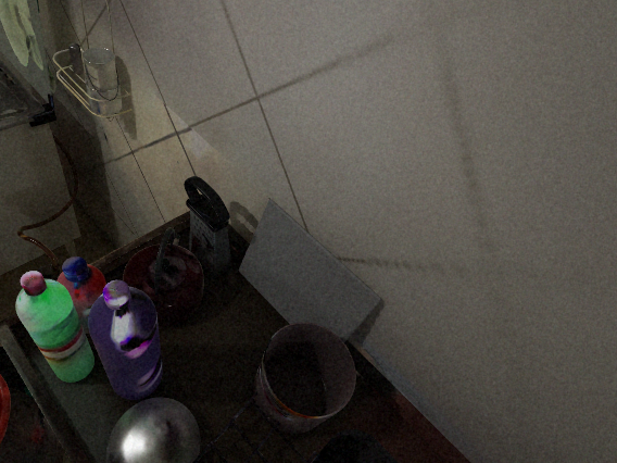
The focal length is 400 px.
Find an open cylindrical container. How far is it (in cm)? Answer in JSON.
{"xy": [306, 398], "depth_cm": 82.5}
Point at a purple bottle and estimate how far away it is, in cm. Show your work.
Position in the image: (115, 341)
Opposite edges: (93, 343), (159, 336)
Size in pixels = √((159 - 93)² + (343 - 336)²) = 66 px
Physical size ≈ 10.1 cm
Distance = focal length × physical size / size in pixels = 400 × 10.1 / 66 = 61.2 cm
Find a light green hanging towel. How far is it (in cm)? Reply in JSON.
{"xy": [13, 7], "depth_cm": 108.9}
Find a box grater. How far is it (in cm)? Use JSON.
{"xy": [205, 243], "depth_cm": 91.9}
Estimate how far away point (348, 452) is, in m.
0.88
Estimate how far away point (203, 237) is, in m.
0.91
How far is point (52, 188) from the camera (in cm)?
147.5
